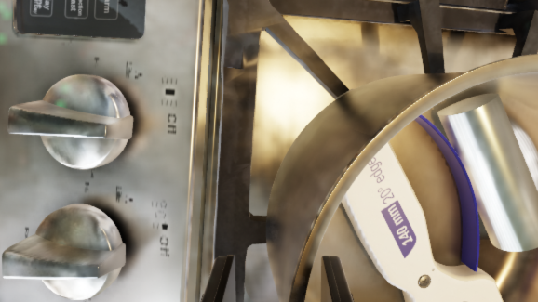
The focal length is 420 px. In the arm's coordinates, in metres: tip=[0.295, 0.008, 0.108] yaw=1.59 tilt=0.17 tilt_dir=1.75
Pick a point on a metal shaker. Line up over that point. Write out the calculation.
Metal shaker: pixel (507, 216)
Where the gripper would land: (243, 175)
Offset right in the image ≈ 0.125 m
Offset up in the image ≈ 0.001 m
Image right, in the arm's axes = (cos(yaw), sin(yaw)) = (cos(1.59), sin(1.59)) = (-0.019, 1.000)
Image up, in the arm's axes = (-sin(yaw), cos(yaw)) = (-1.000, -0.019)
Move = offset right × image right + offset up × image up = 0.125 × (-0.019, 1.000) + 0.001 × (-1.000, -0.019) = (-0.003, 0.125) m
New position = tip + move = (0.295, 0.008) + (-0.003, 0.125) = (0.292, 0.133) m
Distance to move = √((-0.003)² + 0.125²) = 0.125 m
Lined up before the move (within 0.02 m)? 0.125 ≥ 0.02, so no
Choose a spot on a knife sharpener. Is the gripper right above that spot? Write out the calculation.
Knife sharpener: pixel (382, 197)
Where the gripper would land: (243, 175)
Offset right in the image ≈ 0.062 m
Offset up in the image ≈ 0.010 m, ignoring height (the point only appears below the landing spot because of the viewpoint)
Image right, in the arm's axes = (cos(yaw), sin(yaw)) = (cos(1.59), sin(1.59)) = (-0.019, 1.000)
Image up, in the arm's axes = (-sin(yaw), cos(yaw)) = (-1.000, -0.019)
Move = offset right × image right + offset up × image up = 0.062 × (-0.019, 1.000) + 0.010 × (-1.000, -0.019) = (-0.011, 0.062) m
New position = tip + move = (0.295, 0.008) + (-0.011, 0.062) = (0.284, 0.070) m
Distance to move = √((-0.011)² + 0.062²) = 0.063 m
Lined up (within 0.02 m)? 0.063 ≥ 0.02, so no
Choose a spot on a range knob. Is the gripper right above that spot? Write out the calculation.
Range knob: pixel (68, 252)
Where the gripper would land: (243, 175)
Offset right in the image ≈ -0.095 m
Offset up in the image ≈ -0.019 m
Image right, in the arm's axes = (cos(yaw), sin(yaw)) = (cos(1.59), sin(1.59)) = (-0.019, 1.000)
Image up, in the arm's axes = (-sin(yaw), cos(yaw)) = (-1.000, -0.019)
Move = offset right × image right + offset up × image up = -0.095 × (-0.019, 1.000) + (-0.019) × (-1.000, -0.019) = (0.021, -0.095) m
New position = tip + move = (0.295, 0.008) + (0.021, -0.095) = (0.316, -0.087) m
Distance to move = √(0.021² + (-0.095)²) = 0.097 m
Lined up (within 0.02 m)? 0.097 ≥ 0.02, so no
